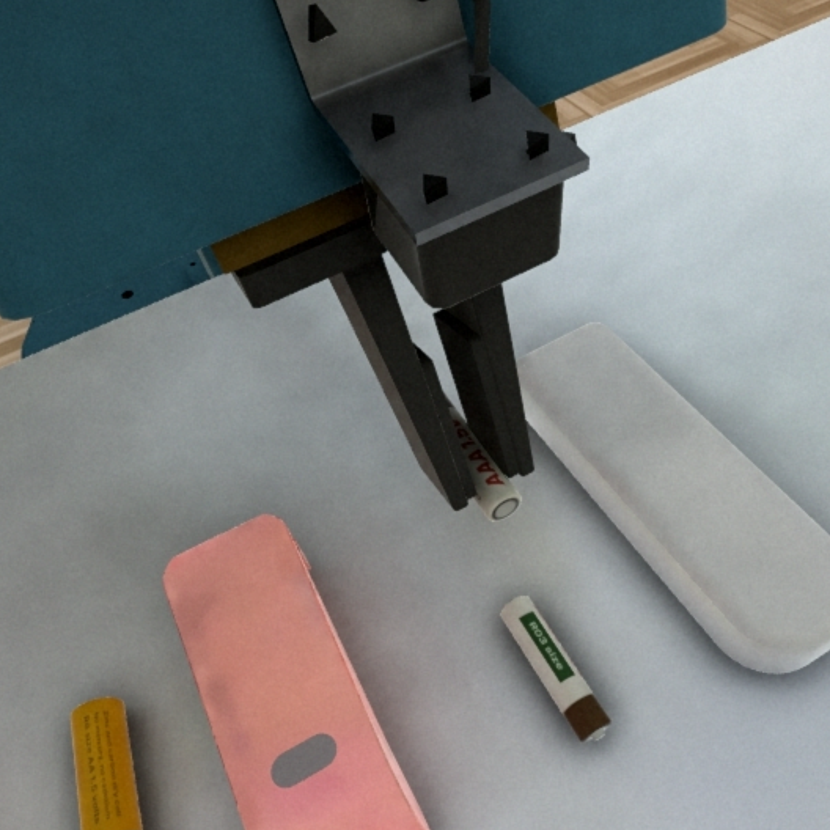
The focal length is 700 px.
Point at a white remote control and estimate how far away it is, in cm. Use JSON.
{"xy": [628, 447], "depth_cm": 21.9}
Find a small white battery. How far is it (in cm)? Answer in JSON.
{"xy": [590, 716], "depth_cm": 18.5}
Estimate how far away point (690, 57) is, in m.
1.447
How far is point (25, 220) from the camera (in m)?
0.101
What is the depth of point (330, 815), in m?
0.154
